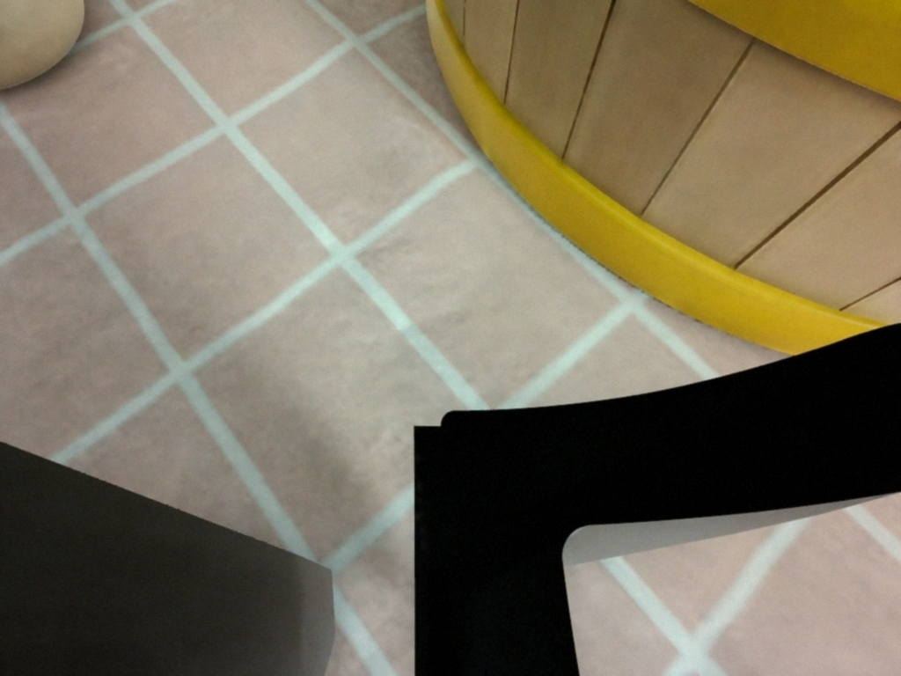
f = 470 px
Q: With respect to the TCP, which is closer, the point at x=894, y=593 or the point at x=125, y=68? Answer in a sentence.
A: Weighing the point at x=894, y=593 against the point at x=125, y=68, the one closer to the hand is the point at x=894, y=593.
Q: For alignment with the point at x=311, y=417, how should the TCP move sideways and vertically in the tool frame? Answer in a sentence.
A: Pointing the fingers straight at the point at x=311, y=417 calls for a shift of 16 millimeters left and 19 millimeters up.
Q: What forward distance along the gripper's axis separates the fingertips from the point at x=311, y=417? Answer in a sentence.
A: The point at x=311, y=417 lies ahead of the gripper tips, along the gripper axis, by 25 millimeters.
